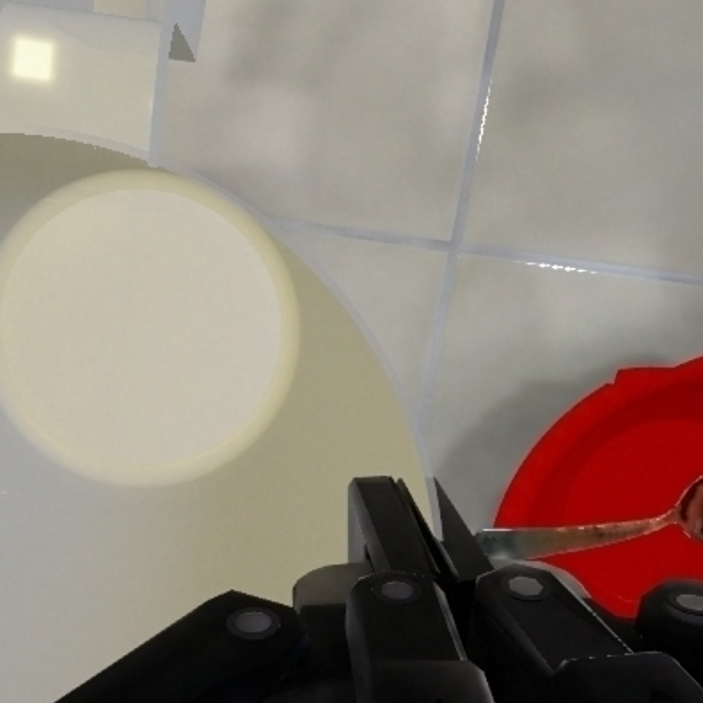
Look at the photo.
Question: Of the two, the spot at (x=68, y=698) and the spot at (x=574, y=107), which is closest to the camera?
Answer: That's the spot at (x=68, y=698).

Question: What distance separates the spot at (x=403, y=251) from the camera (metres)?
Answer: It's about 0.355 m away.

Question: Say the depth of the spot at (x=457, y=251). Report lengths in metres.
Answer: Around 0.357 m.

